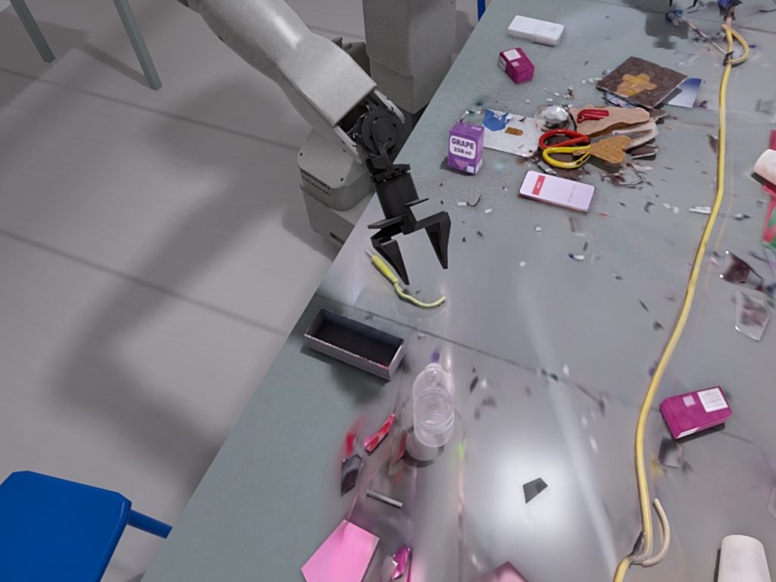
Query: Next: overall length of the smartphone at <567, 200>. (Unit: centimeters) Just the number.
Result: 15.4
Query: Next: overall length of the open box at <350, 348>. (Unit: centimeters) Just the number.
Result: 17.7
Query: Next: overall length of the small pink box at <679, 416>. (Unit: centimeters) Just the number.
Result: 10.0
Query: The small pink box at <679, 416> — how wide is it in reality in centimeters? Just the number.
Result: 6.1
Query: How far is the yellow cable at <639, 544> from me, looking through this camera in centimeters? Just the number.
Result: 92.3
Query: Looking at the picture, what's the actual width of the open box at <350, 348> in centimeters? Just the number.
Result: 7.5
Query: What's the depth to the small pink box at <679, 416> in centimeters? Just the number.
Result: 101.4
